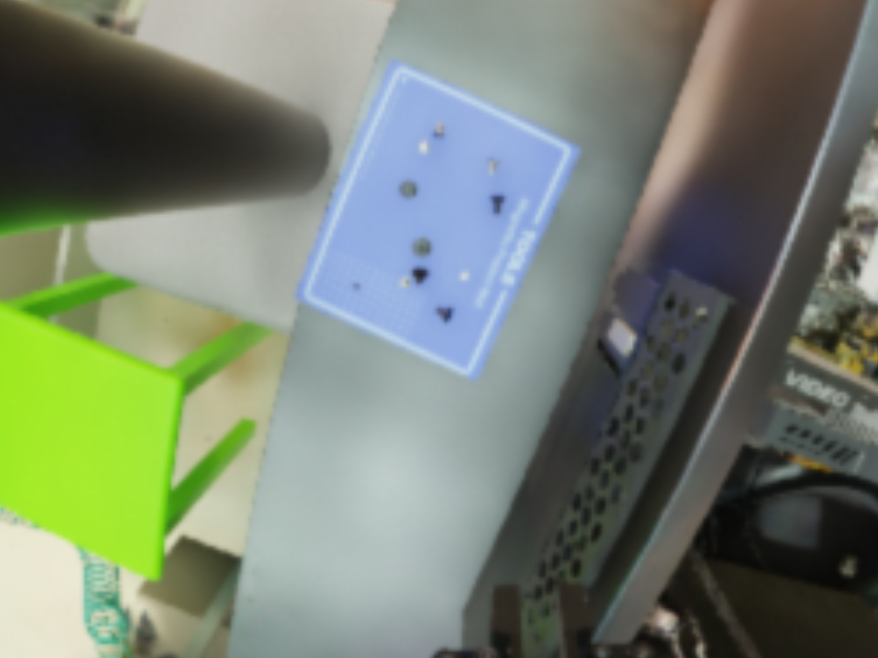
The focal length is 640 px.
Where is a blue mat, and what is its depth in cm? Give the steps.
Pixel: (376, 232)
Endpoints: (381, 336), (487, 101)
Size in the image = sqrt((487 - 381)**2 + (336 - 101)**2) = 258 px
Physical size ~ 14.1 cm
Distance from the camera = focal length * physical size / size in the image = 640 * 14.1 / 258 = 35.0 cm
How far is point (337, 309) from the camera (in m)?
0.347
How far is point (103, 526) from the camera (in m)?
0.725
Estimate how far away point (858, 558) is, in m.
0.371
